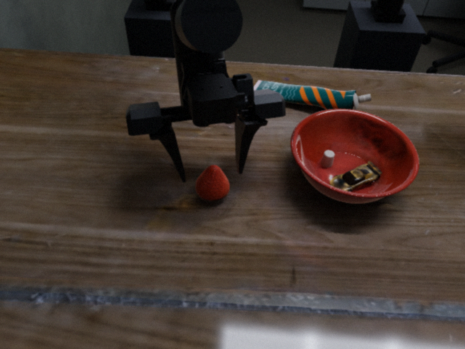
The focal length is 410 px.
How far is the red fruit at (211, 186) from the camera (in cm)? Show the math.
True size ≈ 4.4 cm
Edge pixels: (200, 198), (224, 174)
Size in pixels = √((224 - 200)² + (198 - 174)²) = 34 px
Depth = focal length · true size / size in pixels = 410 · 4.4 / 34 = 53.1 cm
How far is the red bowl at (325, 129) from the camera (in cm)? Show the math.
True size ≈ 16.3 cm
Edge pixels: (292, 156), (418, 156)
Size in pixels = 418 - 292 = 126 px
Depth = focal length · true size / size in pixels = 410 · 16.3 / 126 = 53.0 cm
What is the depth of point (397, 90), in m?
0.716
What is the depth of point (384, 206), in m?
0.538
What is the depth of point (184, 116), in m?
0.475
